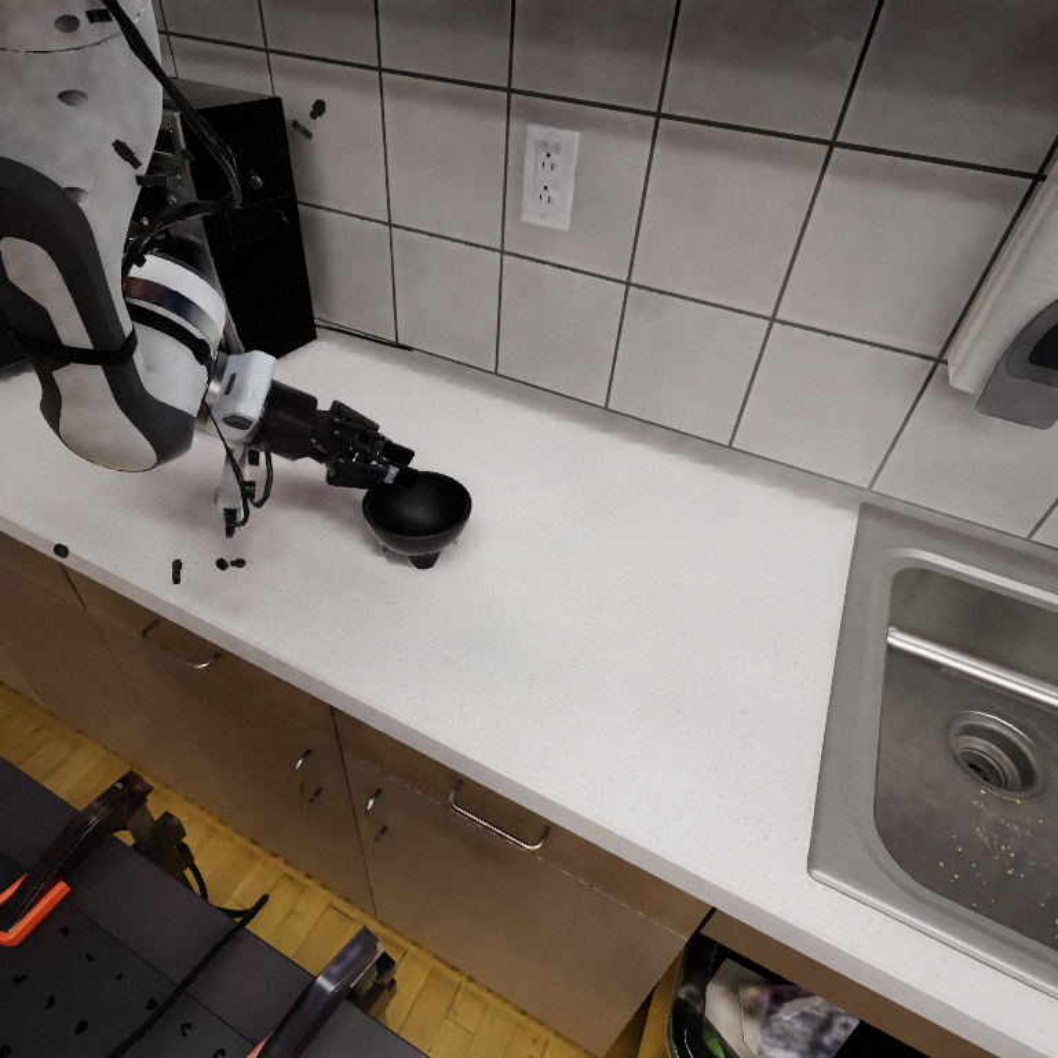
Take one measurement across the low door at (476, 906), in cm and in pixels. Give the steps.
True size ~ 42.8 cm
Opposite edges: (362, 844), (644, 998)
Size in the image = sqrt((644 - 362)**2 + (998 - 844)**2) = 321 px
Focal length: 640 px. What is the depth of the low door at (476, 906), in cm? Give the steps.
Depth = focal length * true size / size in the image = 640 * 42.8 / 321 = 85.3 cm
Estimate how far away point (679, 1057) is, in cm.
71.1
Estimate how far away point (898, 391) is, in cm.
82.2
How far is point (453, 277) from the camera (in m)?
1.017
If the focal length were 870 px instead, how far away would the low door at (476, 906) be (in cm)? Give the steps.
Depth = focal length * true size / size in the image = 870 * 42.8 / 321 = 116.0 cm
